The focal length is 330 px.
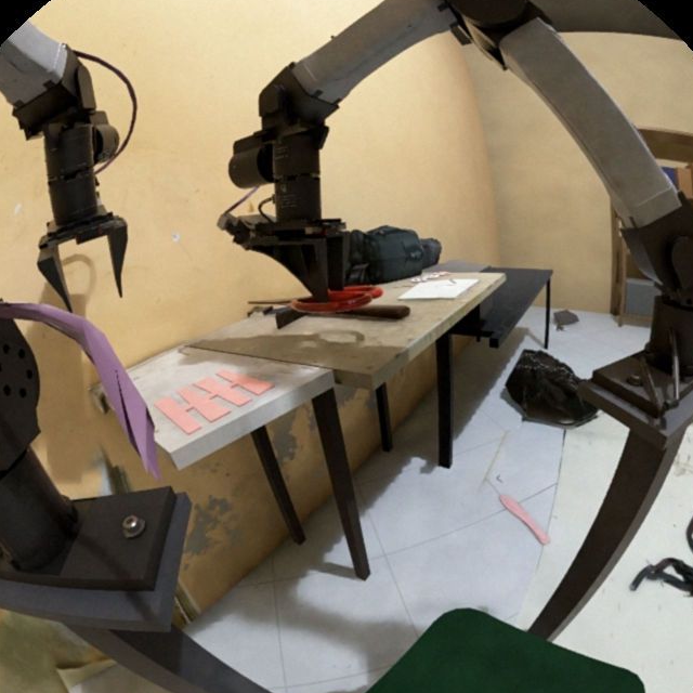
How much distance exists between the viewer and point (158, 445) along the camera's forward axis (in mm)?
250

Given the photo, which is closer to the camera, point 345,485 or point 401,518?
point 345,485

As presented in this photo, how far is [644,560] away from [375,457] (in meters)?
0.987

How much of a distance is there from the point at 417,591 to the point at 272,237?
803 millimetres

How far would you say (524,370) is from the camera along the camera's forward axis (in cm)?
124.0

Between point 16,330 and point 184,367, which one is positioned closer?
point 16,330

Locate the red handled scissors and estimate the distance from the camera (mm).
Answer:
[350, 297], 384 mm

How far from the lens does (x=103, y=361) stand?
0.063m

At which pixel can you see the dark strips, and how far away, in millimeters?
[651,576], 409 millimeters

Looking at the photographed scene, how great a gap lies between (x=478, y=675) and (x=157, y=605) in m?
0.269

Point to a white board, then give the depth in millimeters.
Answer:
(441, 292), 603 millimeters

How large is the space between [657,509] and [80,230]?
141.3 centimetres

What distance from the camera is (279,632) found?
546mm

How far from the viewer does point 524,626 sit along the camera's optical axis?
454 millimetres

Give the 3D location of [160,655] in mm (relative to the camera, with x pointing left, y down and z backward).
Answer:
(156, 252, -150)

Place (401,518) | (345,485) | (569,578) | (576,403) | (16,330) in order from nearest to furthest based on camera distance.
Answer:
(16,330)
(569,578)
(345,485)
(401,518)
(576,403)

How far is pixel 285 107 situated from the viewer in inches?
11.61

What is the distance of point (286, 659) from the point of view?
0.475m

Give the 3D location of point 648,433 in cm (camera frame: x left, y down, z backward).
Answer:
(-21.6, 5.6, -15.7)

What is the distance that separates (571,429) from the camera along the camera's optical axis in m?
1.064

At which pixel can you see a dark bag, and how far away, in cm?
[537,383], 115.5 cm
